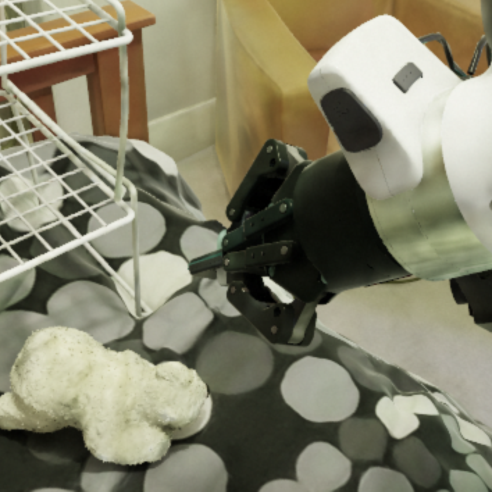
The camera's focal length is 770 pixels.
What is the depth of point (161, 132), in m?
2.309
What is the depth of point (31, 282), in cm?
81.9
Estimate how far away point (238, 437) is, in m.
0.713
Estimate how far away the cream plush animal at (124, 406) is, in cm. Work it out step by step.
True size ≈ 15.9 cm
Edge pixels: (11, 370), (187, 426)
Size in the image = √((187 − 11)² + (426 − 370)²) = 185 px
Depth = focal length × true size ÷ size in the image = 770 × 15.9 ÷ 185 = 66.2 cm
